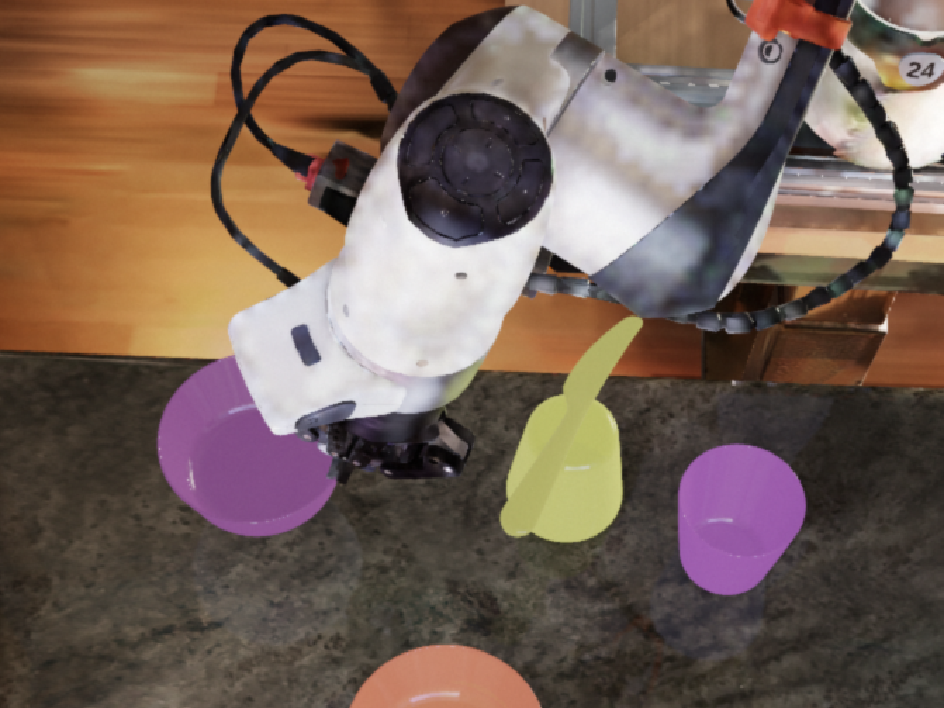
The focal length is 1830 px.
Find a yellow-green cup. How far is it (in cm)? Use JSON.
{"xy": [597, 477], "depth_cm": 113.5}
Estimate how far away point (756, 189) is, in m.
0.852
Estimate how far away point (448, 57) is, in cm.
86.7
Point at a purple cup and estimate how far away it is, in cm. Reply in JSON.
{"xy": [729, 503], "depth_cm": 118.0}
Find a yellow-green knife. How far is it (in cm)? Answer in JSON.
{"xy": [594, 376], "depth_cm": 114.8}
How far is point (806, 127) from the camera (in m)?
1.430
